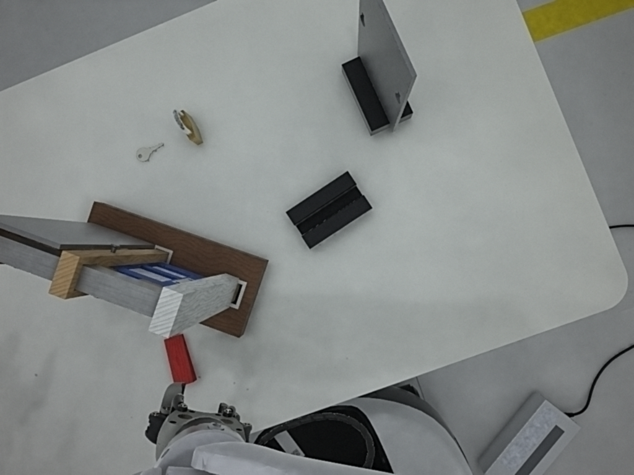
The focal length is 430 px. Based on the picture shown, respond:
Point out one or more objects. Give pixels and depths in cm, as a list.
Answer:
- charger (525, 441): 109.4 cm
- wood-grain post (181, 308): 39.5 cm
- long grey beam (92, 274): 40.4 cm
- grey panel (388, 49): 43.2 cm
- wooden post (61, 275): 39.5 cm
- wedge (181, 368): 59.8 cm

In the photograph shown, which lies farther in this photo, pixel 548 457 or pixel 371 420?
pixel 548 457

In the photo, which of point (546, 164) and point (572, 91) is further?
point (572, 91)

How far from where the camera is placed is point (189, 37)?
620 mm

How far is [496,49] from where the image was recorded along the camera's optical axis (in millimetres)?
586

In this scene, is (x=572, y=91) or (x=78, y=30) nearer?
(x=572, y=91)

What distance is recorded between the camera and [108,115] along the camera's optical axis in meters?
0.627

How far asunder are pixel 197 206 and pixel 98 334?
235 millimetres

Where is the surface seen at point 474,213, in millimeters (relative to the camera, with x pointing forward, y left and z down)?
(583, -214, -33)

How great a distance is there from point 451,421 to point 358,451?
13.41 inches

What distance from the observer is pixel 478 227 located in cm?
58.3

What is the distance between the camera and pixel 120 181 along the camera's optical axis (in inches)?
24.53

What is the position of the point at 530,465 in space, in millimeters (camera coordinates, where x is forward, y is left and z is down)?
(1092, -543, 579)

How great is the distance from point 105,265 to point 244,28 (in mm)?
387

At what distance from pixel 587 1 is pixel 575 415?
1108 mm

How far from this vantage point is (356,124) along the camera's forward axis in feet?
1.963

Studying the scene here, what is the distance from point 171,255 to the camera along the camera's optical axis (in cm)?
58.8

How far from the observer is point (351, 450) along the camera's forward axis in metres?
0.974
